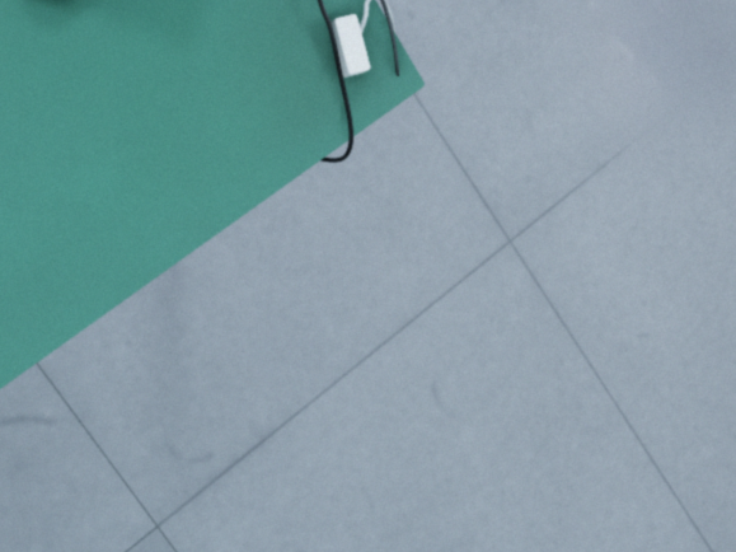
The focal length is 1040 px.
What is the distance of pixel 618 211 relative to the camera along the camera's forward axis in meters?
2.020

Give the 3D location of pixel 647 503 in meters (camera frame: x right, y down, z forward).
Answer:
(0.515, 0.422, 2.048)

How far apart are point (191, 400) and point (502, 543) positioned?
2.086ft

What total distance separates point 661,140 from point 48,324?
146.0cm

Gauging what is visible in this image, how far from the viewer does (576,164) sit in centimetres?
198.4

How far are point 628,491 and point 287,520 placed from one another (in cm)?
66.7

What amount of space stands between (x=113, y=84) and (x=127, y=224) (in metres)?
0.127

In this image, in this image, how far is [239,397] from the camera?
1738mm

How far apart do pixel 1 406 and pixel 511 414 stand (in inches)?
35.40

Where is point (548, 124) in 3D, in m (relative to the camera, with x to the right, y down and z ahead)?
(0.327, -0.281, 1.961)

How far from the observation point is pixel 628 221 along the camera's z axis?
6.654ft

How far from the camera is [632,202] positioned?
203.1 centimetres

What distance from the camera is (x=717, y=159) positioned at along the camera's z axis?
6.905ft

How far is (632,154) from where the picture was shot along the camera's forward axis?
6.662 ft

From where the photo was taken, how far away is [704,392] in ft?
6.877

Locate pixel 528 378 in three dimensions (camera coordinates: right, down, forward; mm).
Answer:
(285, 184, 1949)

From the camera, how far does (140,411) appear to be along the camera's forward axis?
1.674 m
